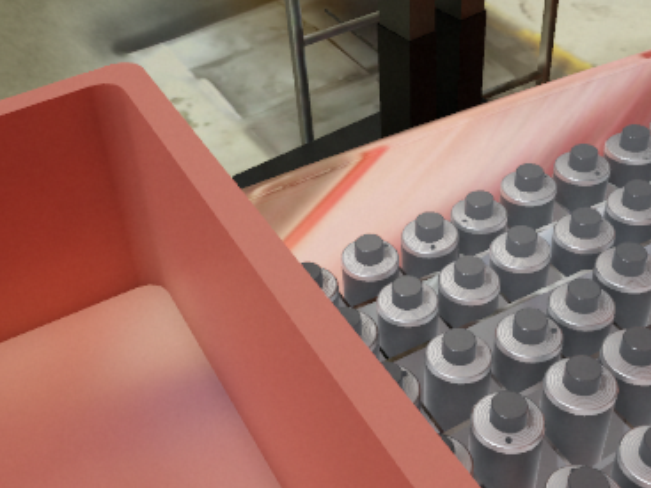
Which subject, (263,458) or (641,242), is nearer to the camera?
(263,458)

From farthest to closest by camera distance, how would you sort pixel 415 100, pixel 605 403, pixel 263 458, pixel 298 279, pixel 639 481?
pixel 415 100 > pixel 605 403 > pixel 639 481 > pixel 263 458 > pixel 298 279

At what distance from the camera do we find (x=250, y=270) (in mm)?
253

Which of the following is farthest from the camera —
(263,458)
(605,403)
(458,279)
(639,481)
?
(458,279)

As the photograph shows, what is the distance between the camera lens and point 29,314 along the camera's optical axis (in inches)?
15.23

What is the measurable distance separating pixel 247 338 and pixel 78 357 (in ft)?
0.419

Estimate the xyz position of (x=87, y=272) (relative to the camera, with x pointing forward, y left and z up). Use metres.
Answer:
(0.391, 0.116, -0.014)

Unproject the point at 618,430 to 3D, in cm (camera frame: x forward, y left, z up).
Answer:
(40.9, -14.5, -9.3)

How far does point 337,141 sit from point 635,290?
4.028ft

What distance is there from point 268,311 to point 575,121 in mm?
360

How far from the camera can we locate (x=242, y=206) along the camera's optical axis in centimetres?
27.3

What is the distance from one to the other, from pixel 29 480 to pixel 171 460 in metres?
0.059

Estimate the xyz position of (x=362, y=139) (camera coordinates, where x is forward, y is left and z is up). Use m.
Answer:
(1.635, -0.074, 0.209)

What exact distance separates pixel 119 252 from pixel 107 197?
0.104 ft

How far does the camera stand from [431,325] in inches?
17.39

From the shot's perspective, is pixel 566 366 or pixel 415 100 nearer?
pixel 566 366

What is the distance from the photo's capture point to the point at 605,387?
15.38 inches

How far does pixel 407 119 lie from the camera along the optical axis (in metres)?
1.281

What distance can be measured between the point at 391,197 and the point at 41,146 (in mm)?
233

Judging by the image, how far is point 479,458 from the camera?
386 millimetres

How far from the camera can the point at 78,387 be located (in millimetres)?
362

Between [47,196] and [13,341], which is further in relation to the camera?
[13,341]

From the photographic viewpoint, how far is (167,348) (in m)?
0.376
